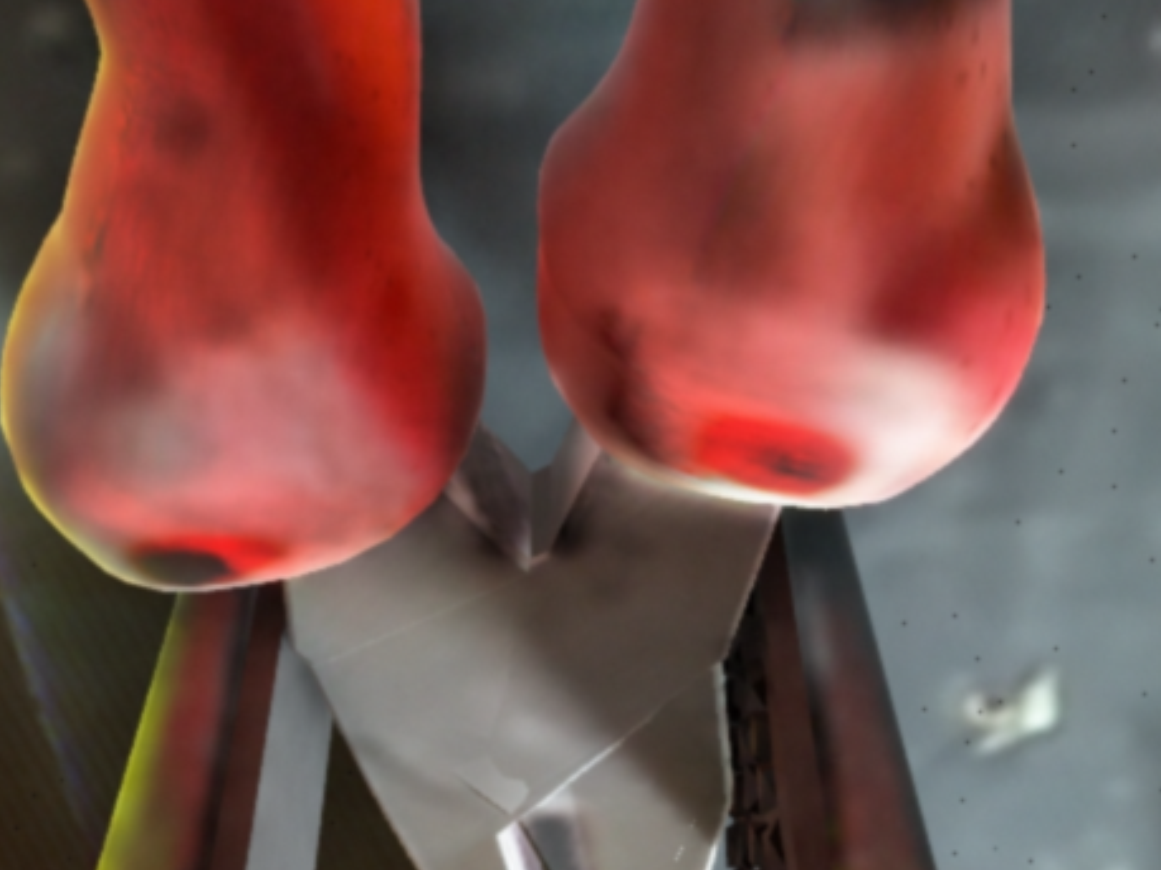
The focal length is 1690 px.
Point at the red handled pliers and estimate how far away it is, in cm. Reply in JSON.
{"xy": [770, 259], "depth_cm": 7.8}
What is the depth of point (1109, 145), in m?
0.124
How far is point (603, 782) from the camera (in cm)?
11.6
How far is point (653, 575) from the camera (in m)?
0.103
